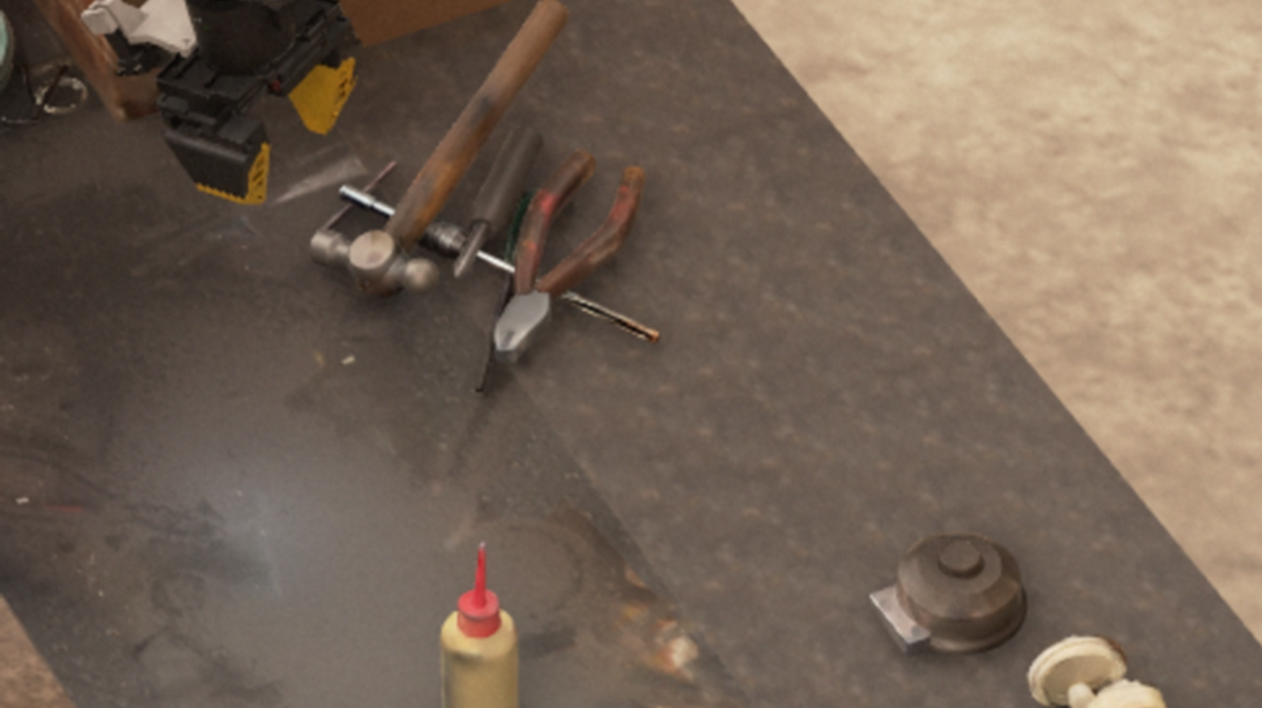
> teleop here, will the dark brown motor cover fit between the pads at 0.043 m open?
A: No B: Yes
A
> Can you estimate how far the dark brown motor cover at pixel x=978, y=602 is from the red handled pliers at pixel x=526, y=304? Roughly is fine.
0.4 m.
